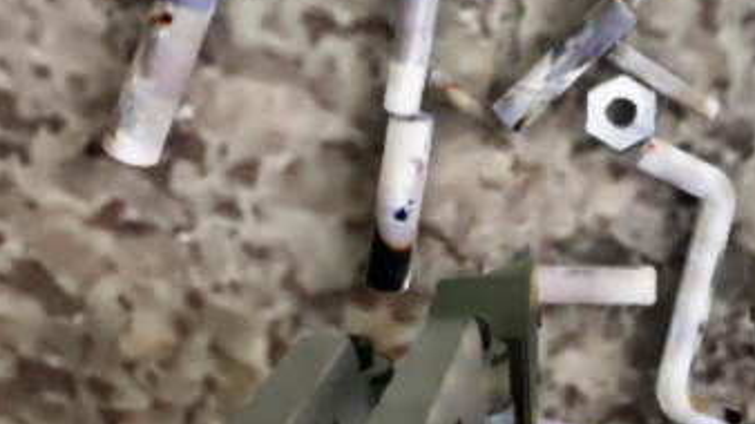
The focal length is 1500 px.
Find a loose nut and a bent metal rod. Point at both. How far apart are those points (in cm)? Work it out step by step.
Loose nut: pixel (644, 99), depth ≈ 26.9 cm
Bent metal rod: pixel (689, 311), depth ≈ 27.4 cm
Difference in the image plane ≈ 4.0 cm
Depth difference = 27.4 − 26.9 = 0.5 cm
Straight-line distance = √(difference in the image plane² + depth difference²) = √(4.0² + 0.5²) = 4.0 cm
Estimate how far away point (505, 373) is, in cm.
16.7
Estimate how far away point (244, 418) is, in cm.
13.2
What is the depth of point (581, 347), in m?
0.28
